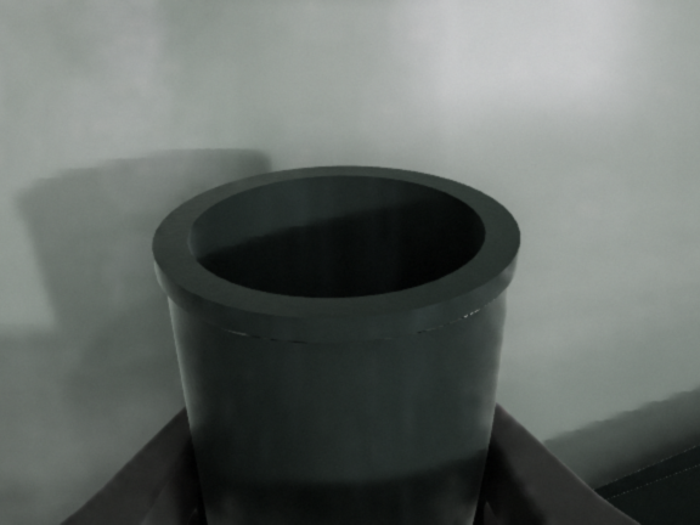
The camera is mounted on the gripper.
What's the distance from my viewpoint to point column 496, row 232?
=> 8.7 centimeters
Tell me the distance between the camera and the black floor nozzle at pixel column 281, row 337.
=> 7.3 centimeters
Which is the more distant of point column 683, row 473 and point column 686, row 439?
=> point column 686, row 439
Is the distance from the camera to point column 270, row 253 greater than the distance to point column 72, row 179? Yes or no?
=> no
